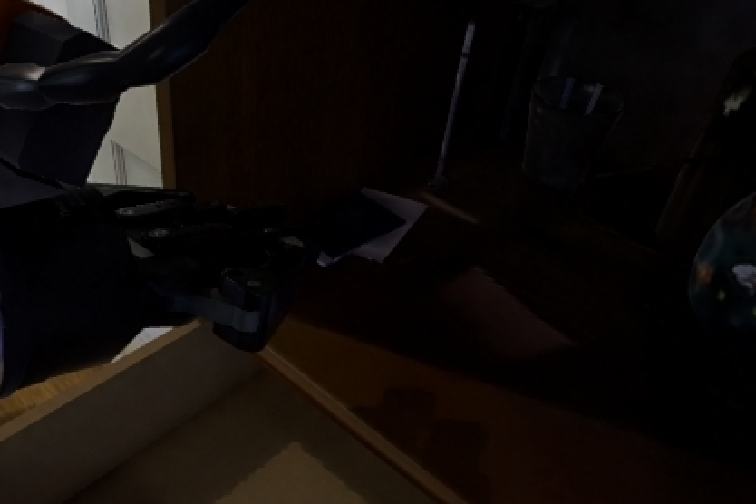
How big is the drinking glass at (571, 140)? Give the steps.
True size ≈ 9.4 cm
Opposite edges: (565, 188), (581, 78)
Size in the image = √((581 - 565)² + (188 - 78)²) = 111 px
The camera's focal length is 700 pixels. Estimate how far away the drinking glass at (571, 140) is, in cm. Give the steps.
Distance from the camera = focal length · true size / size in the image = 700 · 9.4 / 111 = 59.3 cm
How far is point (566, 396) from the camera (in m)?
0.41
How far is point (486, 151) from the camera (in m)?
0.64
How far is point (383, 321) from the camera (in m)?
0.46
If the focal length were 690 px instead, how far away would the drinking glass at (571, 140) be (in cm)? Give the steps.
Distance from the camera = focal length · true size / size in the image = 690 · 9.4 / 111 = 58.4 cm
